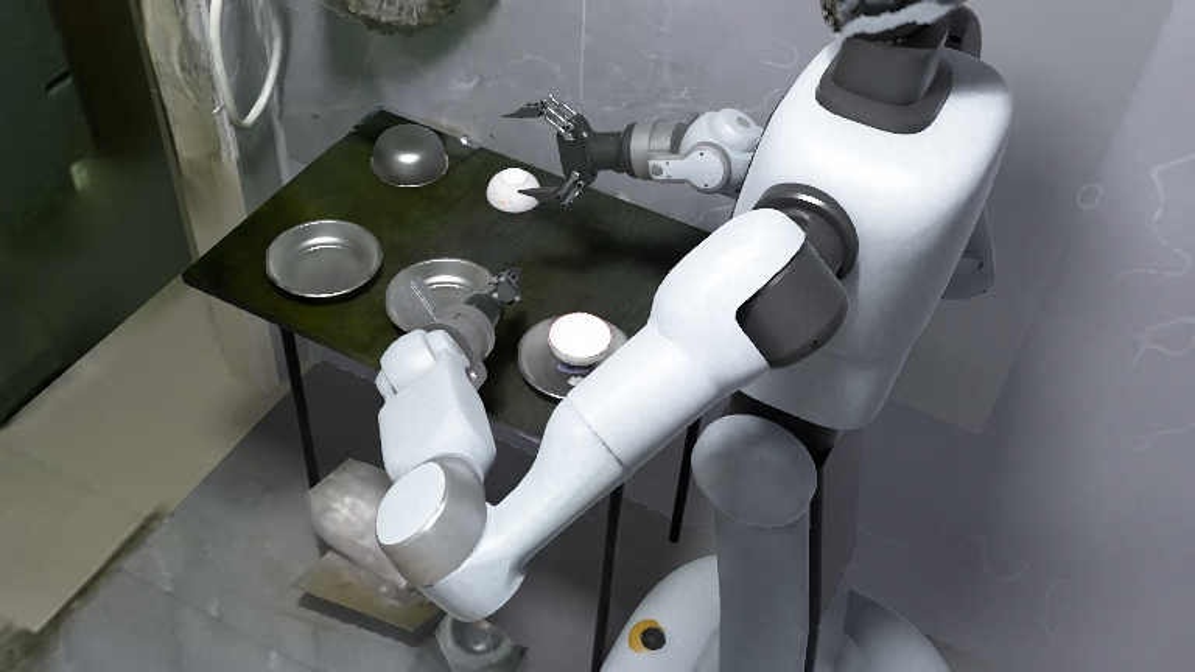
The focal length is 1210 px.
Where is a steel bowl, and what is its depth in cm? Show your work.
Position in the image: (399, 143)
Opposite edges: (372, 155), (447, 155)
Apparent size = 447 − 372 = 75 px
True size ≈ 11.9 cm
Distance from the camera = focal length × true size / apparent size = 1210 × 11.9 / 75 = 192.0 cm
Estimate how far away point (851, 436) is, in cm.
146.6
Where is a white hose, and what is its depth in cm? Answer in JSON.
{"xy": [217, 58], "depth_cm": 188.3}
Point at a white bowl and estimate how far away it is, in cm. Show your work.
Position in the image: (573, 338)
Opposite edges: (549, 339), (611, 339)
Apparent size = 611 − 549 = 62 px
True size ≈ 8.5 cm
Distance from the camera = focal length × true size / apparent size = 1210 × 8.5 / 62 = 165.9 cm
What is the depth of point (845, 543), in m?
1.58
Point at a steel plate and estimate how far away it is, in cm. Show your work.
Position in the image: (315, 262)
Opposite edges: (264, 259), (381, 259)
Apparent size = 381 − 264 = 117 px
True size ≈ 16.6 cm
Distance from the camera = focal length × true size / apparent size = 1210 × 16.6 / 117 = 171.7 cm
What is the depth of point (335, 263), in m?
1.78
